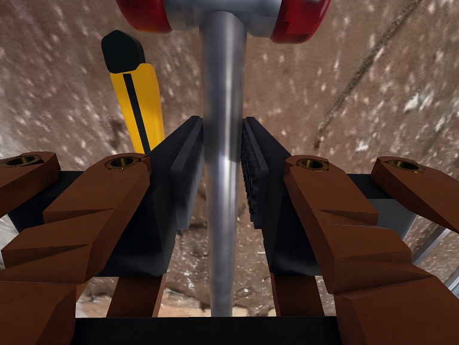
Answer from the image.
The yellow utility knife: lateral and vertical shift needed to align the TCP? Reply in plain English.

48 millimeters left and 19 millimeters up to line up with the yellow utility knife.

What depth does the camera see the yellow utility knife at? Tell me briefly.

122 millimeters, roughly.

